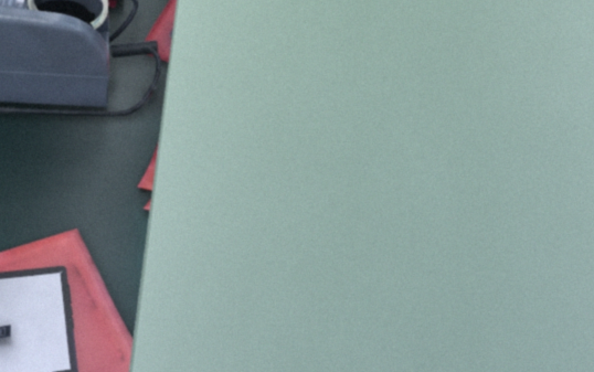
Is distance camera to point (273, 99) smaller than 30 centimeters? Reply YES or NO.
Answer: NO
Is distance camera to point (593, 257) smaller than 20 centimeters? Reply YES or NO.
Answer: NO
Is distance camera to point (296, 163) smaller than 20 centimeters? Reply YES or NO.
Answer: NO
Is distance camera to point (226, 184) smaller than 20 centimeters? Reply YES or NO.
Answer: NO
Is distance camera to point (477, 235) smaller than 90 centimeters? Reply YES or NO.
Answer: YES
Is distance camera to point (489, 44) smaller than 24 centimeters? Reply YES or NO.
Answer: NO
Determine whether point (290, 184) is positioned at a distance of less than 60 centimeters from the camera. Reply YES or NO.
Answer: YES
